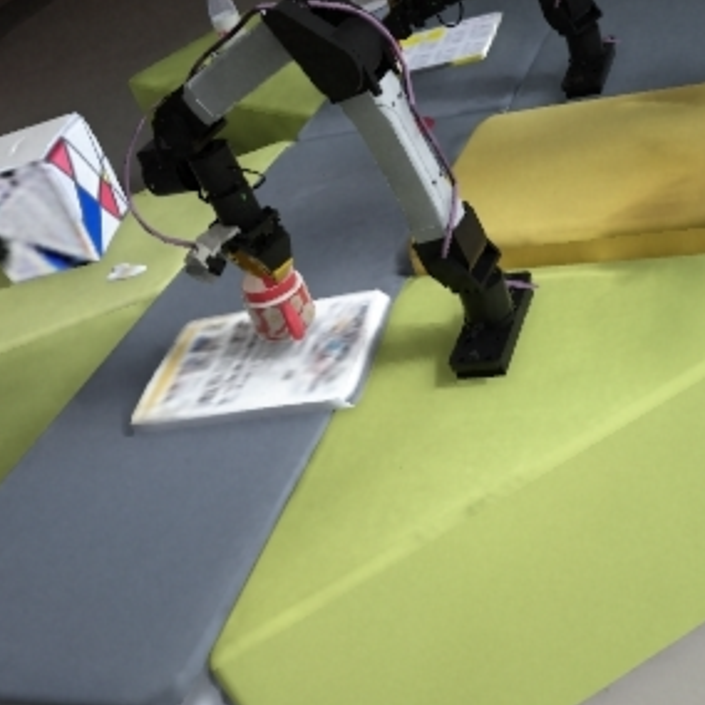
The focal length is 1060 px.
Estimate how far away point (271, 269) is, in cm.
141.2
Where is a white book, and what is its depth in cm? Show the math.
Location: (204, 363)
Edges: (149, 383), (379, 345)
Apparent span = √((379 − 149)² + (383 − 345)²) = 233 px
Real span ≈ 34.4 cm
Depth = focal length × real span ÷ apparent span = 1060 × 34.4 ÷ 233 = 156.5 cm
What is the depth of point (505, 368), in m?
1.314
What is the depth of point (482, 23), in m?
2.324
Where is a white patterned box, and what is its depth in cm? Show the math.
Location: (75, 202)
Edges: (5, 134), (80, 265)
Apparent span = √((80 − 5)² + (265 − 134)²) = 151 px
Real span ≈ 29.6 cm
Depth = focal length × real span ÷ apparent span = 1060 × 29.6 ÷ 151 = 207.8 cm
